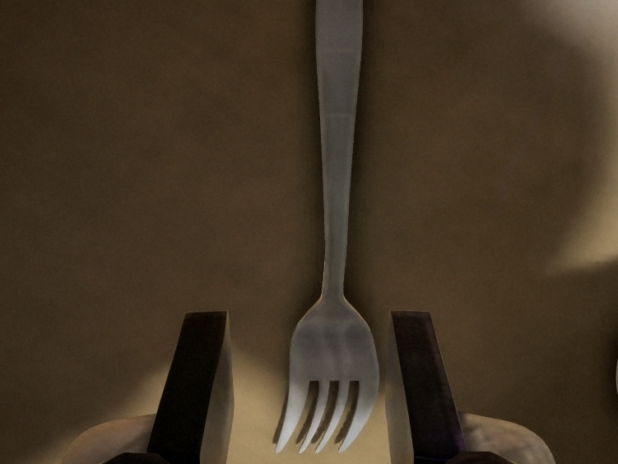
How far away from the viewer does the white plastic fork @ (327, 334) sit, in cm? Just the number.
20.0
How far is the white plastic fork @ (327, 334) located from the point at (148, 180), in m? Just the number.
0.064
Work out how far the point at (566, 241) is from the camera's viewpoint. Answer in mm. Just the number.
192
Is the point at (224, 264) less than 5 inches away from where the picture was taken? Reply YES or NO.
NO
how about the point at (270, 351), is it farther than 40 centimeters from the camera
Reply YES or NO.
NO
